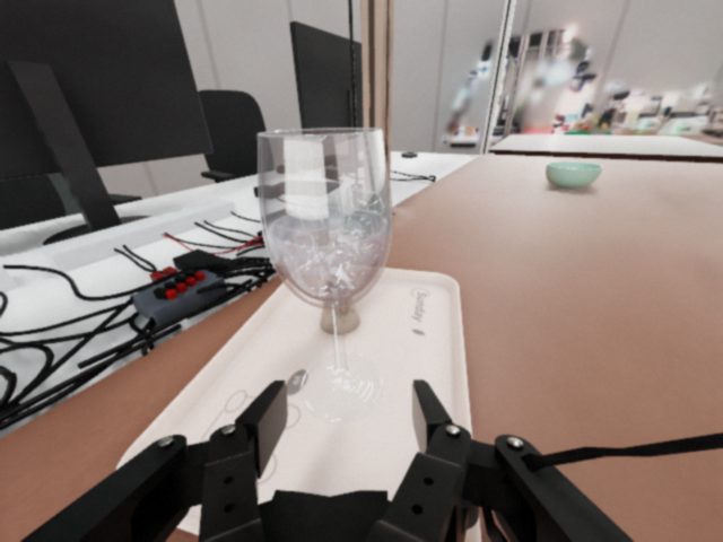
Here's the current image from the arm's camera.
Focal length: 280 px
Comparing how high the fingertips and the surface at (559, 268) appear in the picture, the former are lower.
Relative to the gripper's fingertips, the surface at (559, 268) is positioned 291mm right, 54mm up and 281mm forward.
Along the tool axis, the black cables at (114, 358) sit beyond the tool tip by 110mm.
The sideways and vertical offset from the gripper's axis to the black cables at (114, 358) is 231mm left and 24mm down.
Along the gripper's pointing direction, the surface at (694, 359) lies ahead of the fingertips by 120mm.
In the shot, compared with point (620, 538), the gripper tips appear higher.
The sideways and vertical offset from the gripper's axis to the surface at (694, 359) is 311mm right and 23mm down.
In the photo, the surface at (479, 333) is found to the right of the gripper.
